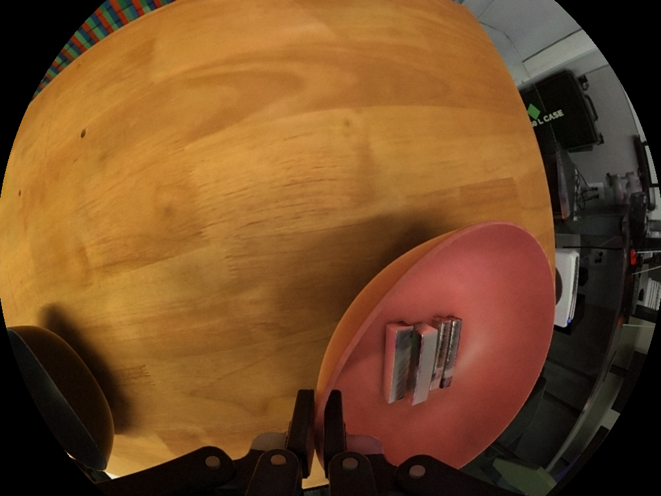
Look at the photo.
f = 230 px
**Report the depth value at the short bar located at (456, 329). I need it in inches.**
5

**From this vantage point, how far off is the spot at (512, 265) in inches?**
5

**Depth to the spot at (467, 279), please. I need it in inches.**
6

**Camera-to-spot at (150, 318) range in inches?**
5

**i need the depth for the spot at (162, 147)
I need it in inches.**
5

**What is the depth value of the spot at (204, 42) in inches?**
5

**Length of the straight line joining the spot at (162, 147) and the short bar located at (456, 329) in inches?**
10

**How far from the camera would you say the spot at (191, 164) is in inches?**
5

